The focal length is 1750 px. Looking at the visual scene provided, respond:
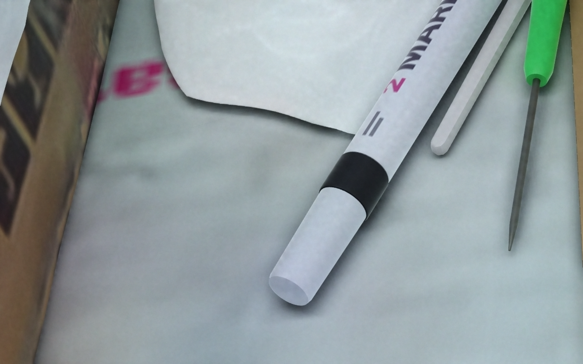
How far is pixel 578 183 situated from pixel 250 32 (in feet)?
0.400

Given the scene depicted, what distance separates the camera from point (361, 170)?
1.512 feet

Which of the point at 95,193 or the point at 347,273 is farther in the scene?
the point at 95,193

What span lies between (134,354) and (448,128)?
10.4cm

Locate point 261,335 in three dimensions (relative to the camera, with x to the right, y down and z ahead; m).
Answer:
(-0.008, 0.040, 0.452)

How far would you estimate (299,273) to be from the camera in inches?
17.52

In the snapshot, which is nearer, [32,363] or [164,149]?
[32,363]

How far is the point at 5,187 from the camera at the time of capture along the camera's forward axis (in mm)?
465

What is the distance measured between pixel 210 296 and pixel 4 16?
91mm

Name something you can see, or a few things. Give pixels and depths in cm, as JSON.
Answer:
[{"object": "white plastic stick", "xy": [503, 38], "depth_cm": 49.3}, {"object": "white marker pen", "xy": [367, 159], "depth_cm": 46.3}, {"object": "green handled awl", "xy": [539, 68], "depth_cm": 47.5}]

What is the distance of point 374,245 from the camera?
0.461m

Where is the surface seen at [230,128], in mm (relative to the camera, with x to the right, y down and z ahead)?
(-18, -15, 508)

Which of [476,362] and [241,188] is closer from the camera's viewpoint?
[476,362]

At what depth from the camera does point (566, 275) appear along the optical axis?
436 mm

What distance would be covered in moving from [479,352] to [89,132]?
15.5 cm

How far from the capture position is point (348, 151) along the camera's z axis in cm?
46.7

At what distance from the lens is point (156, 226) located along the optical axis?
490 millimetres

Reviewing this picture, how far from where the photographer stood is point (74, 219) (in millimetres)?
502
